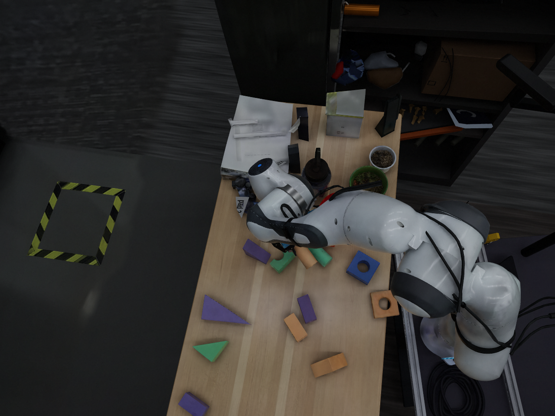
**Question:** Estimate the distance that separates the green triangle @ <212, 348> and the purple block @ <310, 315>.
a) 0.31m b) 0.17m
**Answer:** a

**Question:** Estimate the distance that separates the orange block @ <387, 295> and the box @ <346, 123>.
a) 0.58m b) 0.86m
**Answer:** a

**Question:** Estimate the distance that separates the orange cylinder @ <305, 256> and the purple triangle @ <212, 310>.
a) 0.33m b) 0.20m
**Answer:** a

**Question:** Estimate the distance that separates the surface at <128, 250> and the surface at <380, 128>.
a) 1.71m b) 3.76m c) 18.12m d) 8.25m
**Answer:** a

